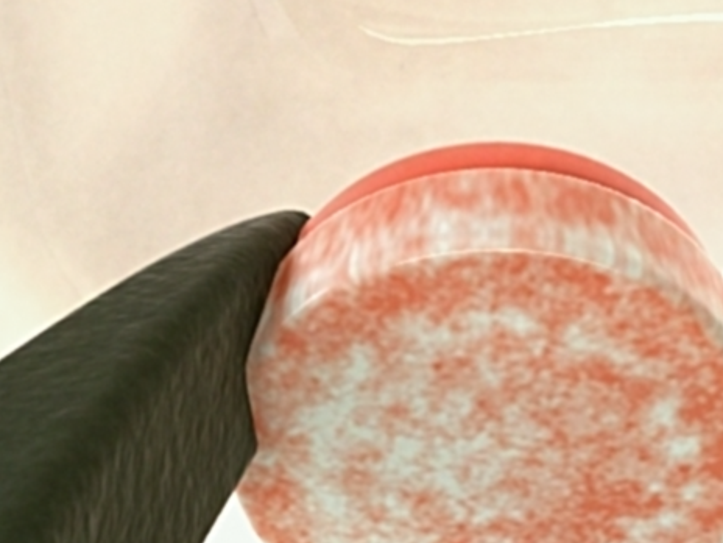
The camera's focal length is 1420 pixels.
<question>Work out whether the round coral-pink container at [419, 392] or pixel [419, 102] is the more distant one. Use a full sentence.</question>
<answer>Of the two, the round coral-pink container at [419, 392] and pixel [419, 102], the farther is pixel [419, 102].</answer>
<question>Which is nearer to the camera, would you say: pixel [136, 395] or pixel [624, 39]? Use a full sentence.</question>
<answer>Between pixel [136, 395] and pixel [624, 39], the one that comes first in depth is pixel [136, 395].</answer>
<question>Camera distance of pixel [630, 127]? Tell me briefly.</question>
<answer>Judging by eye, pixel [630, 127] is 37.1 centimeters from the camera.</answer>
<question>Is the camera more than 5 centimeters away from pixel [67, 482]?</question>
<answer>yes</answer>
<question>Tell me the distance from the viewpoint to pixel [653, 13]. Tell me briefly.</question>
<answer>In camera coordinates, pixel [653, 13] has a depth of 37.7 centimeters.</answer>
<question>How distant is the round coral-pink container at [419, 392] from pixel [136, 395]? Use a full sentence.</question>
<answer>The distance of pixel [136, 395] from the round coral-pink container at [419, 392] is about 3.0 centimeters.</answer>
